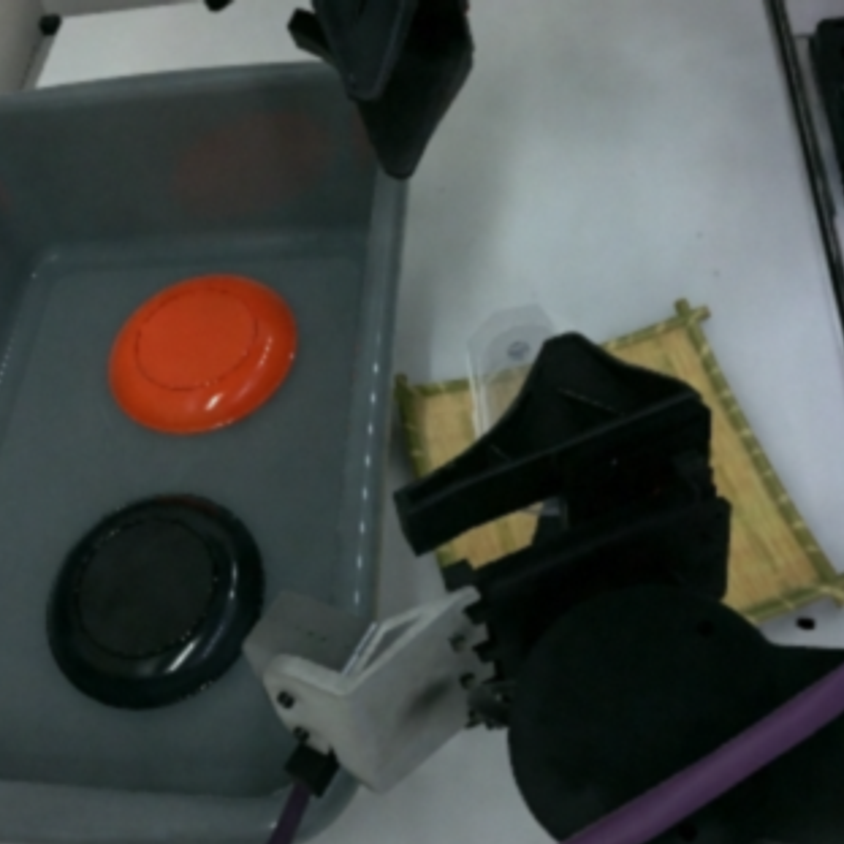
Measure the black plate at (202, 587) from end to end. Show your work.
True size: about 15.1 cm
Edge pixels: (73, 683), (238, 518)
Size in pixels = sqrt((238 - 73)^2 + (683 - 518)^2) = 233 px
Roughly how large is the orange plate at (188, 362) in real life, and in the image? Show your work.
True size: about 15.3 cm
Edge pixels: (114, 398), (290, 310)
Size in pixels = sqrt((290 - 114)^2 + (398 - 310)^2) = 197 px
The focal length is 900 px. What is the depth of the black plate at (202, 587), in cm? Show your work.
Depth = focal length * true size / size in pixels = 900 * 15.1 / 233 = 58.3 cm
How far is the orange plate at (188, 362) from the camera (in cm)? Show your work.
Depth = focal length * true size / size in pixels = 900 * 15.3 / 197 = 69.9 cm
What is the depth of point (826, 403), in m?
0.59
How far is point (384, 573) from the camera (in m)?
0.59
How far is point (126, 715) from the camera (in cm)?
57.1
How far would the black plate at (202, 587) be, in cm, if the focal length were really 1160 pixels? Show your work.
Depth = focal length * true size / size in pixels = 1160 * 15.1 / 233 = 75.2 cm
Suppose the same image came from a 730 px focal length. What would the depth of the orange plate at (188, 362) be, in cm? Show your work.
Depth = focal length * true size / size in pixels = 730 * 15.3 / 197 = 56.7 cm
